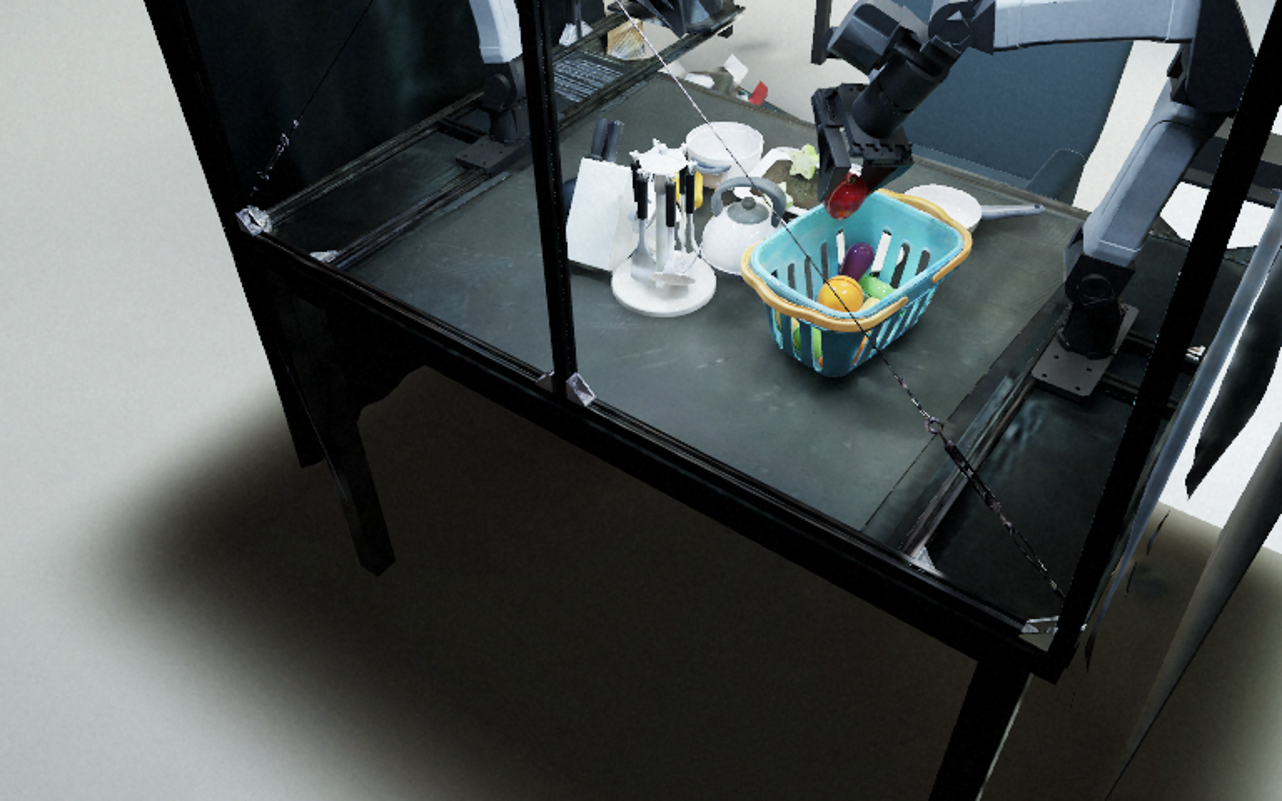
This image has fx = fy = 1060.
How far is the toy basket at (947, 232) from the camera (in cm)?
128.9
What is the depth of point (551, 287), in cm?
114.2
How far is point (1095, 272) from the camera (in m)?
1.189
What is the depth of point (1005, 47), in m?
1.051
